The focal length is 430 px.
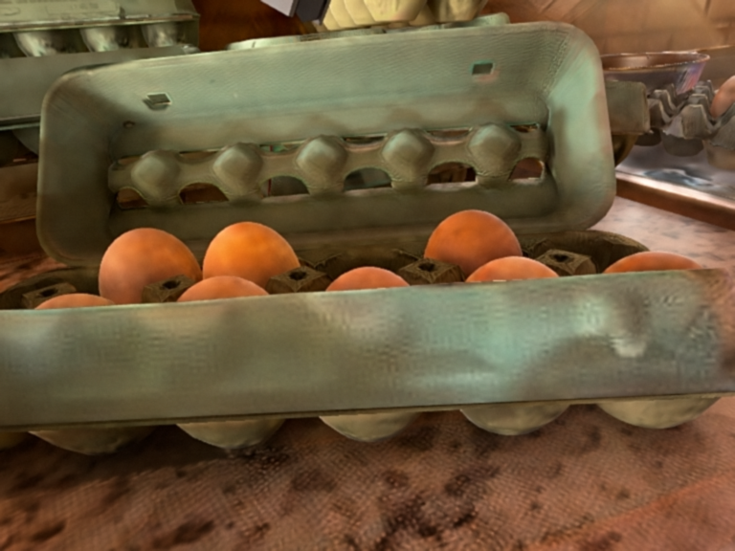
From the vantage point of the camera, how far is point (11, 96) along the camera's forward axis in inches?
11.23

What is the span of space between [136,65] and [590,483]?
0.28m

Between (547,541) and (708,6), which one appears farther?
(708,6)

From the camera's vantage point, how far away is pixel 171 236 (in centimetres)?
19.1

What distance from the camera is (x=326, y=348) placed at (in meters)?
0.12

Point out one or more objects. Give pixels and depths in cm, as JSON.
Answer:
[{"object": "green egg carton", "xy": [140, 352], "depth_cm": 12.4}]

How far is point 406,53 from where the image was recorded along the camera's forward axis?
0.772 ft

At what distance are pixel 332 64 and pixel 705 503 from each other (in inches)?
9.73

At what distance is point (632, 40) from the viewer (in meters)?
0.73

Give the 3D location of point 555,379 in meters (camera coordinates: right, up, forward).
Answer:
(0.052, -0.029, 0.120)

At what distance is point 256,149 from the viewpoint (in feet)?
0.83

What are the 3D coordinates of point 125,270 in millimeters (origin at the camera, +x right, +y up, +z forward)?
(-97, 2, 174)

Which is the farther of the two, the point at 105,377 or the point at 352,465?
the point at 352,465

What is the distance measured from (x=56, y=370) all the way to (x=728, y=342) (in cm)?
18.9

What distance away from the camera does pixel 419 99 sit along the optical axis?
262mm

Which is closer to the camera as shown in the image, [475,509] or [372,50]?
[475,509]

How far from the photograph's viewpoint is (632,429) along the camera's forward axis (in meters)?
0.15

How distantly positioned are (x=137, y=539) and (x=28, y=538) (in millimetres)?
35
